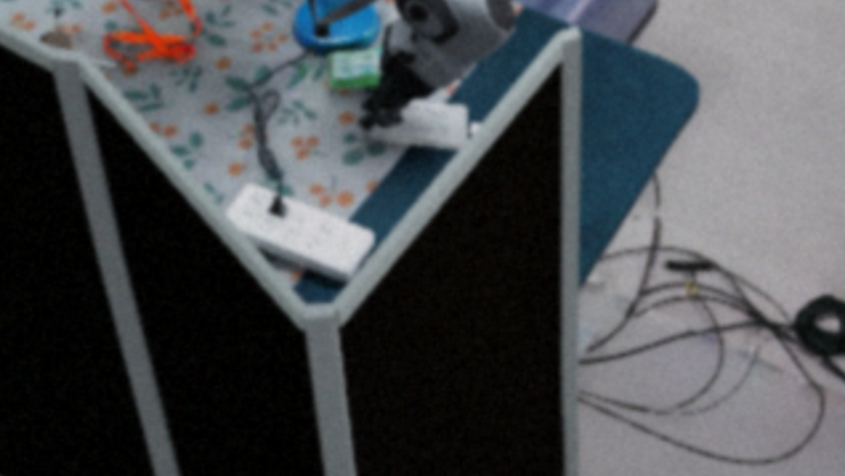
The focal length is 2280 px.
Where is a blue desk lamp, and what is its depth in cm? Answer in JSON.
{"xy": [346, 25], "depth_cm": 378.1}
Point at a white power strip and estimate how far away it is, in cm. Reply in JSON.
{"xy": [264, 230], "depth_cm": 349.7}
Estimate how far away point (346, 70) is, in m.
3.71
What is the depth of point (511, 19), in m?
3.44
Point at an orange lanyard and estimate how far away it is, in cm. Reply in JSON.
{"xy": [131, 35], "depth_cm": 383.1}
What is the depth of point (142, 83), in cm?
376.5
